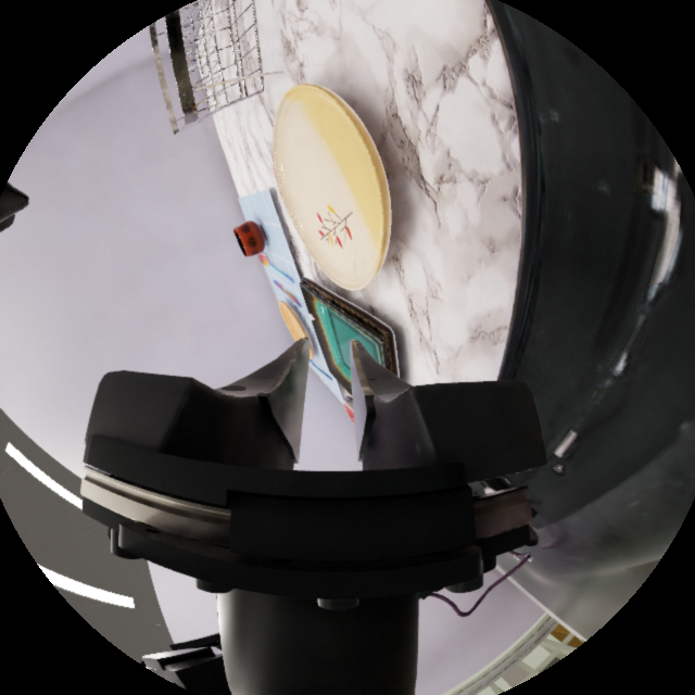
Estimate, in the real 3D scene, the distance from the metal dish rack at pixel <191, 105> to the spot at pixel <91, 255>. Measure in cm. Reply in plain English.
The distance is about 62.6 cm.
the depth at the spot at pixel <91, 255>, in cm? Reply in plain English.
That's 43.0 cm.
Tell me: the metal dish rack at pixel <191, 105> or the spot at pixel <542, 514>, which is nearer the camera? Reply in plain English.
Should be the metal dish rack at pixel <191, 105>.
